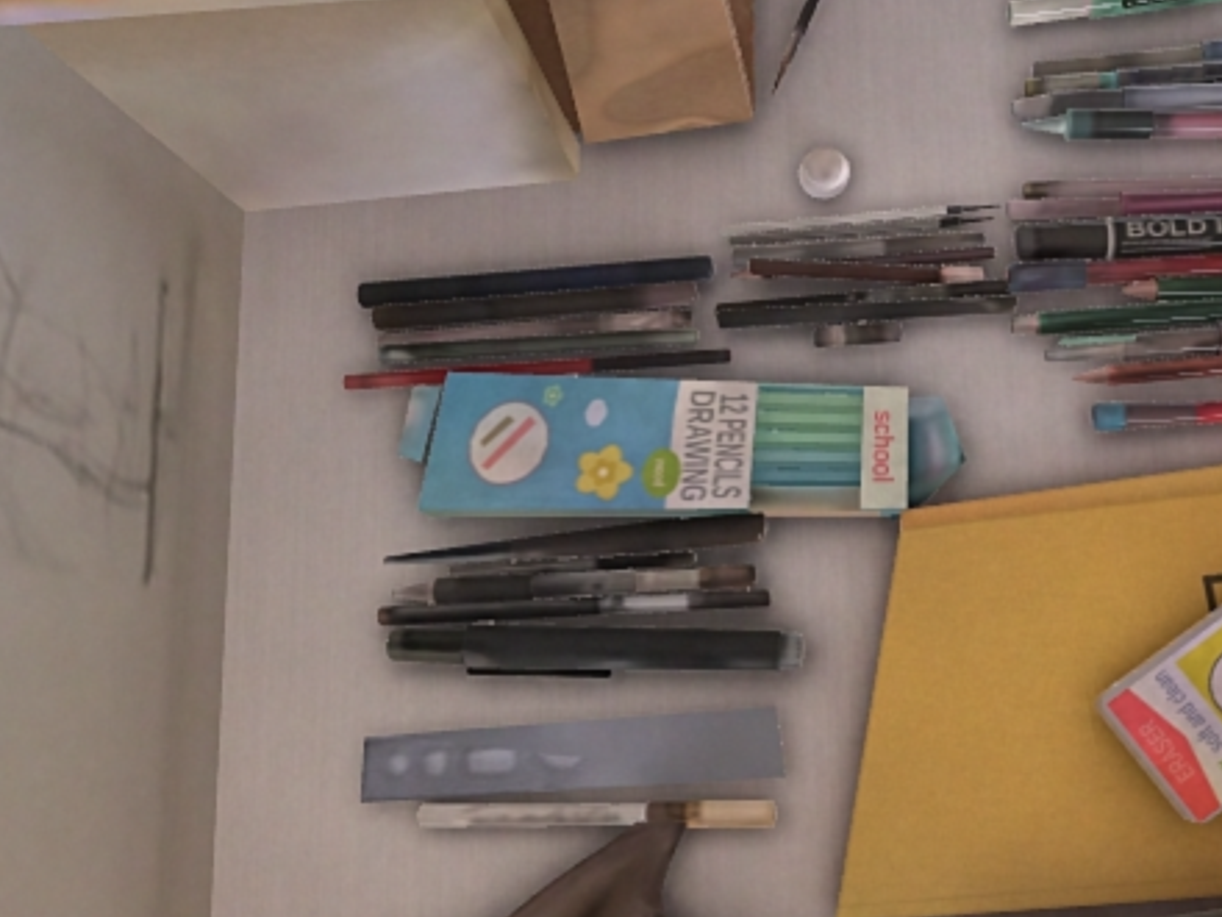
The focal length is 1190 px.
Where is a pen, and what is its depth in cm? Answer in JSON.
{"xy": [1117, 420], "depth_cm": 42.2}
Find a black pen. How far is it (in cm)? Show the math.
Position in the image: (545, 607)
Endpoints: (378, 616), (771, 598)
Size in pixels = sqrt((771 - 378)**2 + (616 - 598)**2) = 393 px
Physical size ~ 15.0 cm
Distance = focal length * physical size / size in pixels = 1190 * 15.0 / 393 = 45.4 cm
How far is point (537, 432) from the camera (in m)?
0.448
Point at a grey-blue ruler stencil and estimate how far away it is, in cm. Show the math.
Position in the image: (609, 765)
Endpoints: (364, 769), (780, 741)
Size in pixels = sqrt((780 - 364)**2 + (769 - 741)**2) = 417 px
Physical size ~ 15.7 cm
Distance = focal length * physical size / size in pixels = 1190 * 15.7 / 417 = 44.8 cm
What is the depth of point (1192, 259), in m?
0.431
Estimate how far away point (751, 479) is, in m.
0.434
